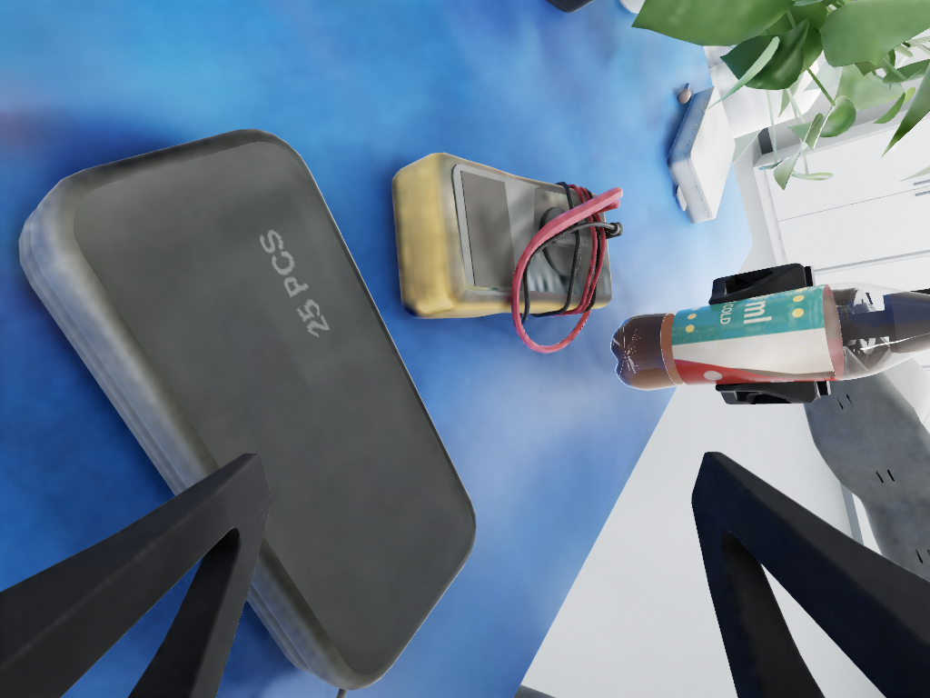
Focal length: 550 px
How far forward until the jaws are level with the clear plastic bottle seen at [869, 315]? approx. 21.4 cm
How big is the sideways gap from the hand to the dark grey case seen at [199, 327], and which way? left: 9.2 cm
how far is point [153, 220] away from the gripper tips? approx. 13.2 cm
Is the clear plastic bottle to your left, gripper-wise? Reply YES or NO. NO
